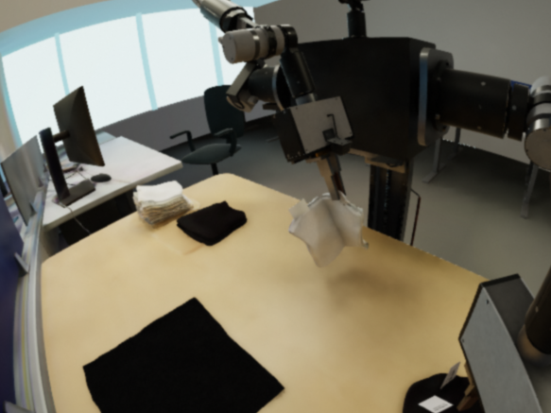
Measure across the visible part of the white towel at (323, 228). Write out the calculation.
Real span ~ 12.9 cm
Endpoints: (299, 238), (363, 212)
Apparent span = sqrt((363 - 299)**2 + (238 - 212)**2) = 69 px
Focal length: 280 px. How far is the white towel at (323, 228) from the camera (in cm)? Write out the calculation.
Depth = focal length * real span / apparent span = 280 * 12.9 / 69 = 52.3 cm
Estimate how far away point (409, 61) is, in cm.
42.3
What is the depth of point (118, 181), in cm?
119.1
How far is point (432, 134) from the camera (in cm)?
49.1
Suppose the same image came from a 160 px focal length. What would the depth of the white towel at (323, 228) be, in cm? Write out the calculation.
Depth = focal length * real span / apparent span = 160 * 12.9 / 69 = 29.9 cm
